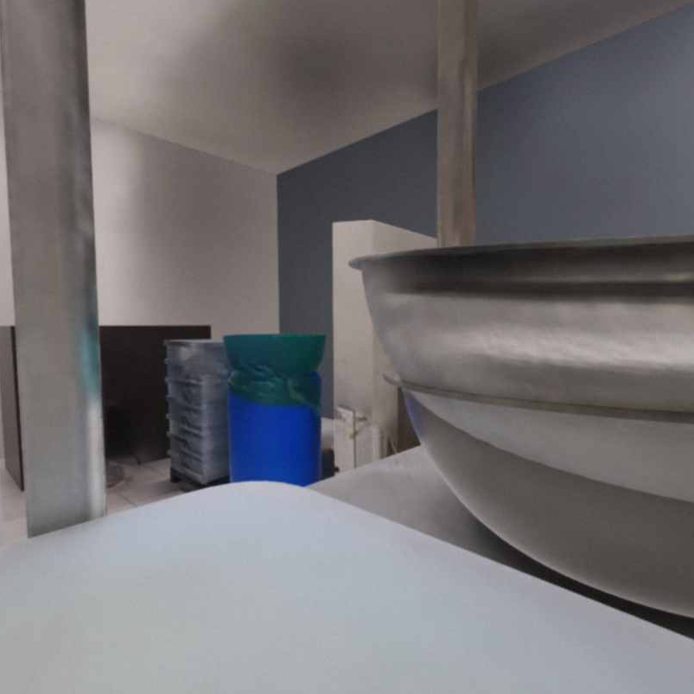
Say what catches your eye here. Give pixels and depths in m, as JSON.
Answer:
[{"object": "steel shelf post", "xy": [55, 318], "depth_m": 0.125}, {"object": "large metal bowl", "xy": [599, 325], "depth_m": 0.087}]

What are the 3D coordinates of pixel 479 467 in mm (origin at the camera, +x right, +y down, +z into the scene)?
(41, 39, 129)

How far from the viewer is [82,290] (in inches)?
5.09

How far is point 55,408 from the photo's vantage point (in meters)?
0.125

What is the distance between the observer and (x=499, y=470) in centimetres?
12.2

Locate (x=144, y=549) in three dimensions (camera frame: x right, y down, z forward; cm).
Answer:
(-5.3, 5.4, 10.9)

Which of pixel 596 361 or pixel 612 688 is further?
pixel 596 361

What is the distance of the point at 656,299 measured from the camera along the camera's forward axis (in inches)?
3.19

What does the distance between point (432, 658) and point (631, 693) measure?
0.031 meters

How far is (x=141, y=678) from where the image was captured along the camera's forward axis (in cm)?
6.9

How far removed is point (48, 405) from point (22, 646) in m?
0.066

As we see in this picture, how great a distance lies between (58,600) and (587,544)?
130 millimetres

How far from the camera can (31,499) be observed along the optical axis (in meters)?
0.121

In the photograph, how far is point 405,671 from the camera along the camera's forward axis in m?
0.069

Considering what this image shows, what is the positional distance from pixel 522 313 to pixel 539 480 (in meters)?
0.047

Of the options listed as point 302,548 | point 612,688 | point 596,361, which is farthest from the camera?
point 302,548

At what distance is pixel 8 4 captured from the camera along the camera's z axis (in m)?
0.117

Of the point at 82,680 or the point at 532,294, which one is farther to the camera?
the point at 532,294
